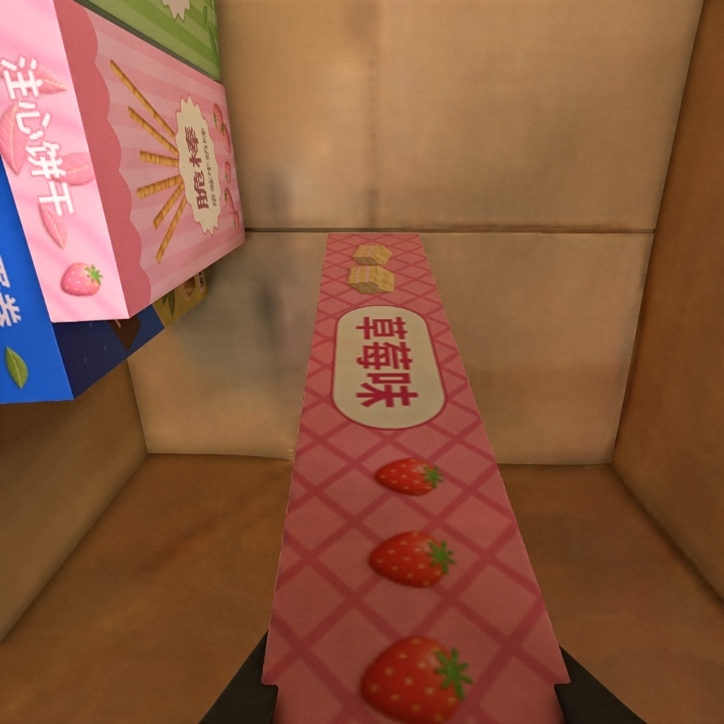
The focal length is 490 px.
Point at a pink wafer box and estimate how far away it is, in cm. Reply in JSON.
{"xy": [388, 643], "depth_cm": 6.6}
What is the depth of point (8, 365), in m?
0.158
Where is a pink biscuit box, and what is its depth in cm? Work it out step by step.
Pixel: (78, 99)
Edges: (97, 14), (139, 311)
Size in the image = √((139 - 97)² + (311 - 14)²) = 300 px
True size ≈ 8.2 cm
Depth = focal length · true size / size in the image = 490 · 8.2 / 300 = 13.4 cm
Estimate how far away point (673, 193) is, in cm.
27.2
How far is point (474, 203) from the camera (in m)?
0.284
